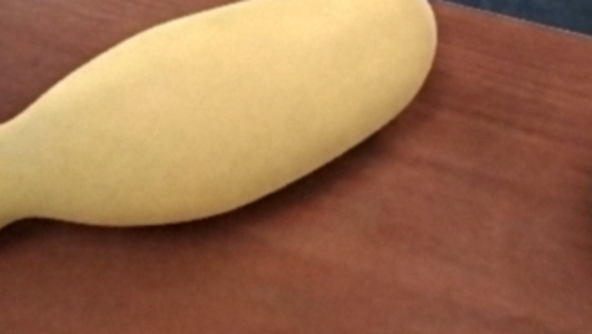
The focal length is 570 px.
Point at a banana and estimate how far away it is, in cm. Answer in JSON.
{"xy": [164, 109], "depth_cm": 7.2}
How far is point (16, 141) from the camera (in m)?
0.073
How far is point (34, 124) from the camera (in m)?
0.073
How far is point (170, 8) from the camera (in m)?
0.142
